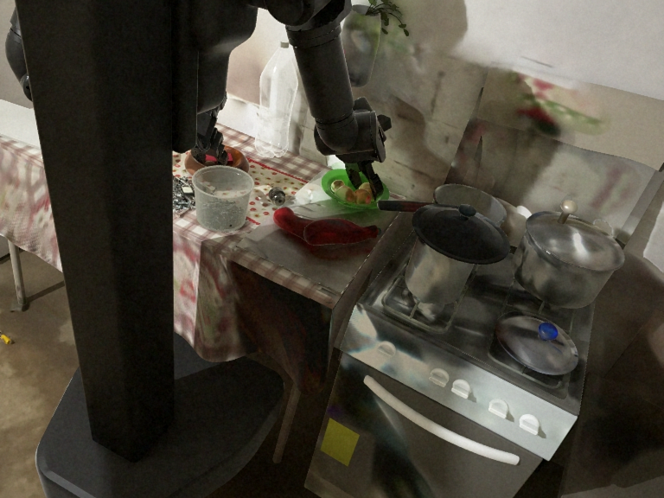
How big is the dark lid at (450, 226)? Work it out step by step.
Actual span ≈ 21.0 cm
Opposite edges: (416, 210), (507, 255)
Apparent span = sqrt((507 - 416)^2 + (255 - 210)^2) = 102 px
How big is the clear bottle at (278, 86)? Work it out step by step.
Actual span ≈ 33.2 cm
Opposite edges: (272, 158), (282, 47)
Apparent span = sqrt((282 - 272)^2 + (158 - 47)^2) = 111 px
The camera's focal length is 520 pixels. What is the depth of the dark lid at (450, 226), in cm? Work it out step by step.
Depth = focal length * actual span / apparent span = 520 * 21.0 / 102 = 107.1 cm
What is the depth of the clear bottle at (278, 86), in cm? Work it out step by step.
Depth = focal length * actual span / apparent span = 520 * 33.2 / 111 = 155.5 cm
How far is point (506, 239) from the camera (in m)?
1.088
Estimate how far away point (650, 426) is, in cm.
145.6
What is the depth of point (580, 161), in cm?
130.2
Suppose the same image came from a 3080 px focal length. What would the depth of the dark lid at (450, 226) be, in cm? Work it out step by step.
Depth = focal length * actual span / apparent span = 3080 * 21.0 / 102 = 634.1 cm
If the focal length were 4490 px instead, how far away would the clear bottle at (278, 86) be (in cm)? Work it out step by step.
Depth = focal length * actual span / apparent span = 4490 * 33.2 / 111 = 1343.0 cm
